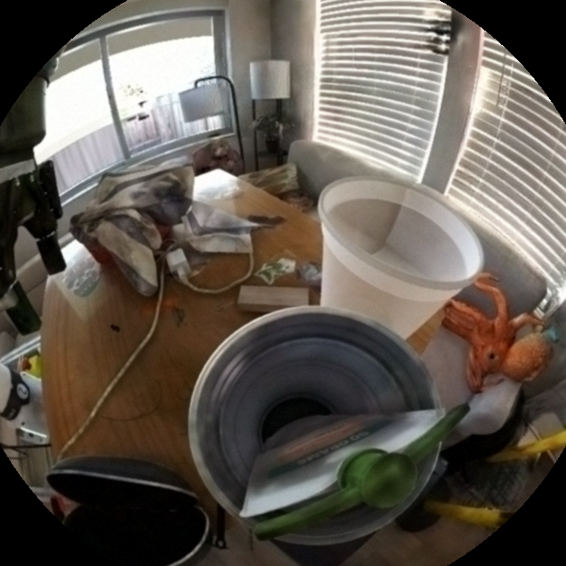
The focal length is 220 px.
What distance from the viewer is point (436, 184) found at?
34.77 inches

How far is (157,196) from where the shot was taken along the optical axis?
245 millimetres

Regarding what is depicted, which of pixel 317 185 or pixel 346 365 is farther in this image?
pixel 317 185

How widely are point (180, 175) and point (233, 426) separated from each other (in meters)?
0.31

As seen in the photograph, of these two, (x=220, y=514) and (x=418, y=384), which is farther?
(x=220, y=514)

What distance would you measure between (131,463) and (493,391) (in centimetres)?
93.5

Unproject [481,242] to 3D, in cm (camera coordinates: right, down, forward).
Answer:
(87.6, -18.1, 70.1)

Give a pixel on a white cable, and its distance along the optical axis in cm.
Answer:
[129, 363], 18.4 cm

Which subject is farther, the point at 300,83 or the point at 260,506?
the point at 300,83

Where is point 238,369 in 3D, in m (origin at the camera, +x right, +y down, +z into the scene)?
(-0.020, 0.039, 0.096)

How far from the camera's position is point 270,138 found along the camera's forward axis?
1.50 metres

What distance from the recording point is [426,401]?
71 mm

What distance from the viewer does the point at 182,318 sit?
0.777 feet

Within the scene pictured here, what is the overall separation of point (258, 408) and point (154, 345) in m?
0.14

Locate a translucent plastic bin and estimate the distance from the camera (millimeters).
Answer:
(383,227), 187 millimeters

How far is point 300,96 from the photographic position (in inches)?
49.79

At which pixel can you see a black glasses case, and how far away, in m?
(148, 492), 0.107 m

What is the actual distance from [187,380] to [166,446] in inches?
2.81

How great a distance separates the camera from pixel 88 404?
157 millimetres

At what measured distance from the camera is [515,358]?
43.9 centimetres
